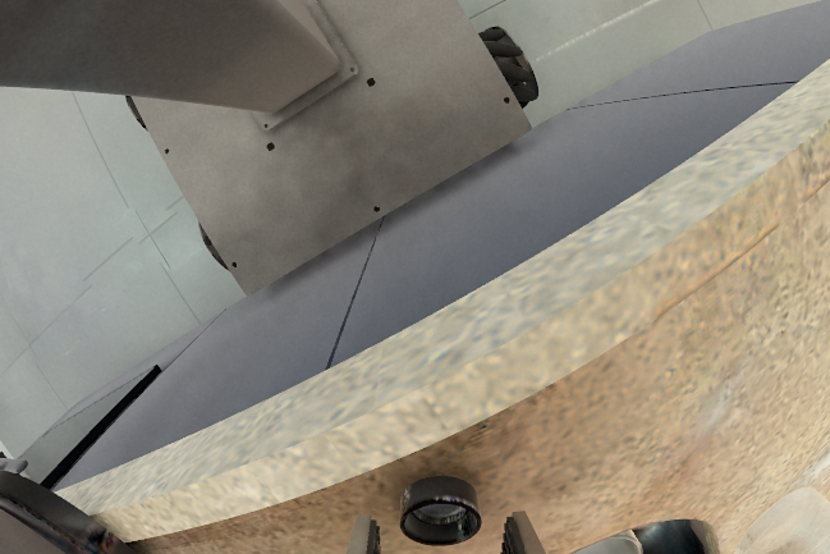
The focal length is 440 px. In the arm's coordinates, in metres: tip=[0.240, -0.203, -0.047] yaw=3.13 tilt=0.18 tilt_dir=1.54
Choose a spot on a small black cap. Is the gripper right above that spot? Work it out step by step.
Small black cap: at (443, 522)
Spot straight below the gripper: (439, 500)
Gap right in the picture: about 0.001 m
Gap up in the picture: about -0.011 m
Picture right, in the arm's axes = (cos(yaw), sin(yaw)) = (cos(3.13), sin(3.13)) = (-1.000, 0.012)
Picture up, in the arm's axes = (-sin(yaw), cos(yaw)) = (-0.012, -1.000)
Move = gap right * picture right + gap up * picture up = 0.001 * (-1.000, 0.012) + (-0.011) * (-0.012, -1.000) = (-0.001, 0.011) m
New position = tip + move = (0.240, -0.203) + (-0.001, 0.011) = (0.239, -0.192) m
Length of the move = sqrt((-0.001)^2 + 0.011^2) = 0.011 m
Lined up (within 0.02 m)? 0.011 < 0.02, so yes
